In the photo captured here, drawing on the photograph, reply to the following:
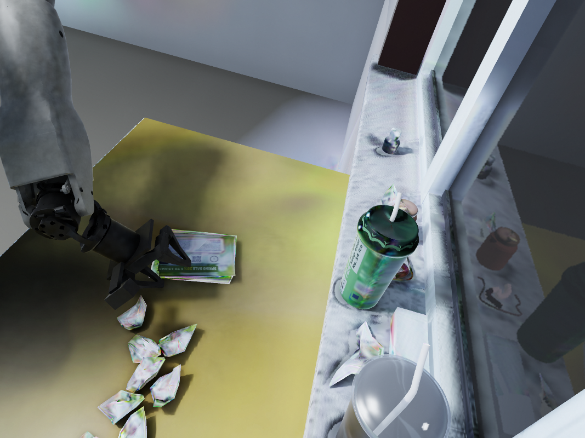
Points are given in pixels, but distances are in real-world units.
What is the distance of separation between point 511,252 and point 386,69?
37.90 inches

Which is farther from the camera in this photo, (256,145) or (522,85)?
(256,145)

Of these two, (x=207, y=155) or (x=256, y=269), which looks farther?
(x=207, y=155)

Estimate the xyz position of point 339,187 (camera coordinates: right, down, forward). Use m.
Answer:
(0.123, -0.083, 1.085)

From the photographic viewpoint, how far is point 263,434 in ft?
1.990

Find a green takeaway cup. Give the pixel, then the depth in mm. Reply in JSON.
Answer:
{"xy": [358, 292], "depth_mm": 564}

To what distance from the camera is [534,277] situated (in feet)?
1.370

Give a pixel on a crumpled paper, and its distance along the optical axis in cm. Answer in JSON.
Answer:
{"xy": [177, 338], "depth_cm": 67.5}

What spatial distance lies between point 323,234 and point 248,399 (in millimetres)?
416

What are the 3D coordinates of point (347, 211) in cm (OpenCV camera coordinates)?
(10.1, -1.4, 74.7)

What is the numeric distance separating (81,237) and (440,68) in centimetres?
99.2

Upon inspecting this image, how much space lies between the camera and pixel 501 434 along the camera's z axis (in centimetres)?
39.8

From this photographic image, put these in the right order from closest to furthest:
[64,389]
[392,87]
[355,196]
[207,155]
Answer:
[64,389] → [355,196] → [207,155] → [392,87]

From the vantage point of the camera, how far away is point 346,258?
658 millimetres

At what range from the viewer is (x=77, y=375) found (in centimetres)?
61.9

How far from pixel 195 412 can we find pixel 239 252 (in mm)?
331

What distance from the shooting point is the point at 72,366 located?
628 mm

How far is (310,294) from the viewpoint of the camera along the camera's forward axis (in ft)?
2.659

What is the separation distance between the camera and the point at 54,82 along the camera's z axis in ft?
1.949
